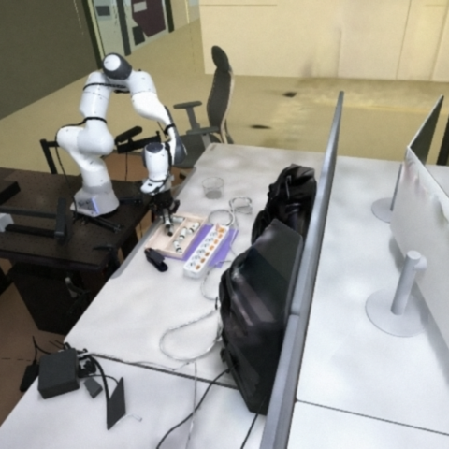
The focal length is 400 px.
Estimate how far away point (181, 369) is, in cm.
128.0
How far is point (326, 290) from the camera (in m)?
1.54
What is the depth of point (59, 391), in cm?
120.6
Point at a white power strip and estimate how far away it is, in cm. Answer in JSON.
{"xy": [218, 235], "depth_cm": 175.4}
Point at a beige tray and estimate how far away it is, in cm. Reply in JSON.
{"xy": [158, 241], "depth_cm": 178.5}
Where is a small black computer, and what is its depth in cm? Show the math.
Pixel: (65, 374)
Edges: (56, 351), (67, 392)
Size in pixels = sqrt((67 - 56)^2 + (392 - 351)^2) = 42 px
True size ≈ 13.7 cm
Distance = focal length * true size / size in pixels = 400 * 13.7 / 42 = 130.5 cm
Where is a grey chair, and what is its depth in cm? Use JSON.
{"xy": [218, 124], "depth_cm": 325.9}
